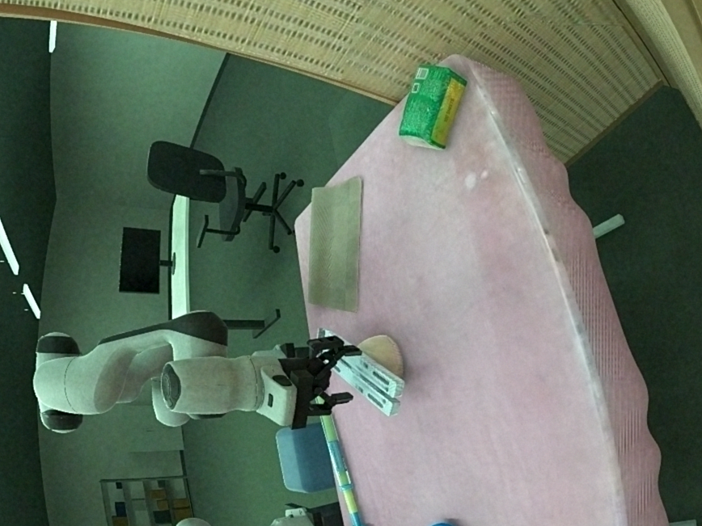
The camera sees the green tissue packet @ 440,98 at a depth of 0.632 meters.
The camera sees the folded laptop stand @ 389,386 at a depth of 0.648 meters.
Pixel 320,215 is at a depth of 1.024 meters.
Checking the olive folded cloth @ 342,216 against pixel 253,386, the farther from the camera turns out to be the olive folded cloth @ 342,216.
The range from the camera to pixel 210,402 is 0.526 meters.
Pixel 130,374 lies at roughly 0.854 meters from the camera.
